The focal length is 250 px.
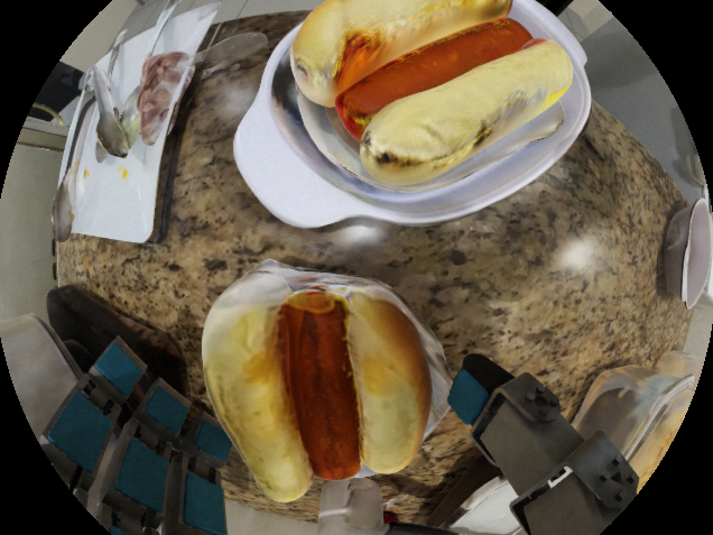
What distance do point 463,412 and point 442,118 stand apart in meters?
0.115

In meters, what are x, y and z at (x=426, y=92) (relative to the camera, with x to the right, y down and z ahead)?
(0.025, -0.063, 0.072)

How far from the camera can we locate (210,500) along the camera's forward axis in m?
0.067

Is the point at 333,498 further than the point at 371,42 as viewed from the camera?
Yes

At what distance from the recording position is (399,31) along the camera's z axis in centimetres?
6.8

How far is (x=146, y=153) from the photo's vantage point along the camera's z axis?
0.448ft

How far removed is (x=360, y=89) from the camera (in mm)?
83

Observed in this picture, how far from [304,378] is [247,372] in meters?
0.031

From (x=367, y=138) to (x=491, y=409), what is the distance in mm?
119

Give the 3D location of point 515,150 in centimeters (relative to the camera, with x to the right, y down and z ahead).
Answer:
(8.1, -6.0, 10.0)

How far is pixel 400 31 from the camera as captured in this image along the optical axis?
6.8cm

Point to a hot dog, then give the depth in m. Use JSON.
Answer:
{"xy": [237, 352], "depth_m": 0.079}

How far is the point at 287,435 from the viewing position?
10.2cm

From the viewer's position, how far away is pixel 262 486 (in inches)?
3.60

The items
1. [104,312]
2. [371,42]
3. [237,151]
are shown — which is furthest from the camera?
[104,312]

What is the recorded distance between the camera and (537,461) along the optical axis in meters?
0.049

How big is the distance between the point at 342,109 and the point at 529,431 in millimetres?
141

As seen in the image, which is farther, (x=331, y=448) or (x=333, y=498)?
(x=333, y=498)
